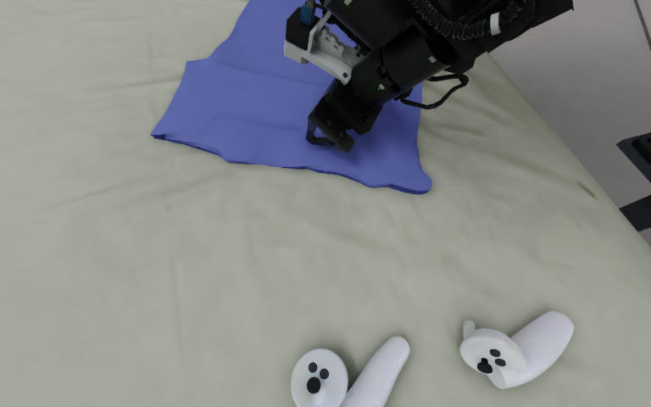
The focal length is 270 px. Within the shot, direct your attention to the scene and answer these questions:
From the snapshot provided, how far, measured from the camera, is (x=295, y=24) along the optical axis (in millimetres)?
295

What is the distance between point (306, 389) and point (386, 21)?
33.0 cm

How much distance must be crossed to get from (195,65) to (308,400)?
0.528 metres

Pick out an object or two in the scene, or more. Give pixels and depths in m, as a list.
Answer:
- white vr controller [309, 387]: 0.243 m

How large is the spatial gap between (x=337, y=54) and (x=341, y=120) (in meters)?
0.073

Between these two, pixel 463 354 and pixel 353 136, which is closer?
pixel 463 354

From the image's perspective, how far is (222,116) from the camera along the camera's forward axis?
0.427m

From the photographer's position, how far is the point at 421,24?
230mm

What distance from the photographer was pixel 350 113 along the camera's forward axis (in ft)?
1.046

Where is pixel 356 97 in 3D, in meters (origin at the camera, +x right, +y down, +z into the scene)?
(0.036, -0.125, 0.321)

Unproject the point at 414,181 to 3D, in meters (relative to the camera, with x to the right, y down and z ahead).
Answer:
(0.122, -0.029, 0.373)

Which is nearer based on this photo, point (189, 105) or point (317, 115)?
point (317, 115)

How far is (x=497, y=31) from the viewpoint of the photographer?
0.186 metres

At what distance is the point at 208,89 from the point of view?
0.451 m

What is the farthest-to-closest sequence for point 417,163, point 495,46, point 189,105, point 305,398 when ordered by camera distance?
point 189,105 > point 417,163 > point 305,398 > point 495,46

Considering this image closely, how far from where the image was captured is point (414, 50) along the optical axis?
0.809 feet

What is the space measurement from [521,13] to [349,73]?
0.169m

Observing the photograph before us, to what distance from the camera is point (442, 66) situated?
25.2 cm
